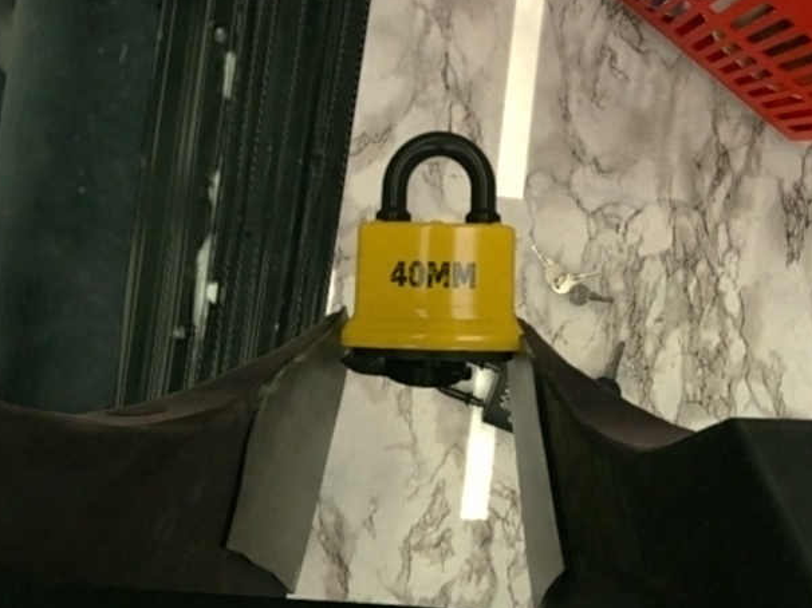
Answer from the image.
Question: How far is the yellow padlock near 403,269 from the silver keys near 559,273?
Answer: ~28.6 centimeters

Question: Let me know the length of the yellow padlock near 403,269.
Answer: ~7.1 centimeters

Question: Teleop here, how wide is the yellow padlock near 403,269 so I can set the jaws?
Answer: ~4.3 centimeters

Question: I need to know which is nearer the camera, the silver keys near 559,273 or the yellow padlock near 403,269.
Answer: the yellow padlock

